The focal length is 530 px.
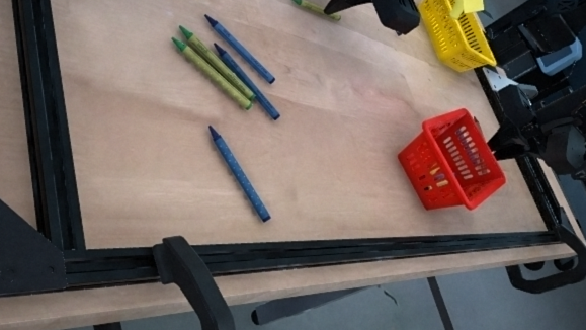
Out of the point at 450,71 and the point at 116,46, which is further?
the point at 450,71

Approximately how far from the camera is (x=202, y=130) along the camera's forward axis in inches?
17.27

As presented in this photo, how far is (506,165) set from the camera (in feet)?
3.048

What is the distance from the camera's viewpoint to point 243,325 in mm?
1452

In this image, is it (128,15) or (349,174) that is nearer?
(128,15)

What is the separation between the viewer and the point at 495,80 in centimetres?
104.2

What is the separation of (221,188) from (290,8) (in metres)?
0.299

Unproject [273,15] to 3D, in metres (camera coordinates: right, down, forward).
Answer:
(-0.022, -0.168, 0.599)

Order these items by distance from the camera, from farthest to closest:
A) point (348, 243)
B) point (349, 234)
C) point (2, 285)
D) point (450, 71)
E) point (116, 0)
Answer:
1. point (450, 71)
2. point (349, 234)
3. point (348, 243)
4. point (116, 0)
5. point (2, 285)

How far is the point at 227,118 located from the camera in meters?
0.466

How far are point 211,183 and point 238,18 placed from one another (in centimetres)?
20.9

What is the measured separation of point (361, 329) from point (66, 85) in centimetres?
159.9

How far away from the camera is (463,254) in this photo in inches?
26.30

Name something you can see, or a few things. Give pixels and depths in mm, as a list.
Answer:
- yellow basket [444, 36]: 914 mm
- blue crayon [234, 164]: 436 mm
- red basket [445, 126]: 707 mm
- yellow-green crayon [302, 1]: 644 mm
- green crayon [186, 50]: 457 mm

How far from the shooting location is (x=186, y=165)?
409mm

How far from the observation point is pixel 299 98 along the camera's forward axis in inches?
22.08

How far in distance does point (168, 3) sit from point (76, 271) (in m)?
0.272

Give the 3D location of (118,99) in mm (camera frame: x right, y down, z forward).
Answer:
(-128, -48, 390)
